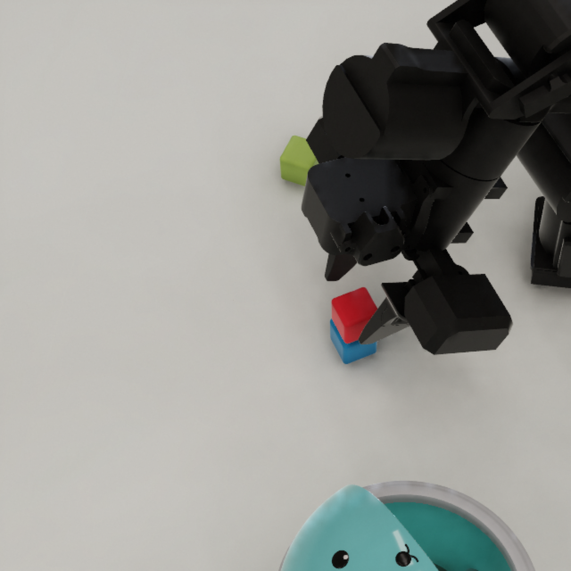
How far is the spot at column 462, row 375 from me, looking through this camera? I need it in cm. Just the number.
97.2
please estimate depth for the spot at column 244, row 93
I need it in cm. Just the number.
112.0
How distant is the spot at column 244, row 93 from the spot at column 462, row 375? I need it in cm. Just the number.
30.6
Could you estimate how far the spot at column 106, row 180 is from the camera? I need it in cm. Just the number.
107.8
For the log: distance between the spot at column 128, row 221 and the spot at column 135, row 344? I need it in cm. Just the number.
10.9
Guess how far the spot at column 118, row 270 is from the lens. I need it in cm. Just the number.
103.2
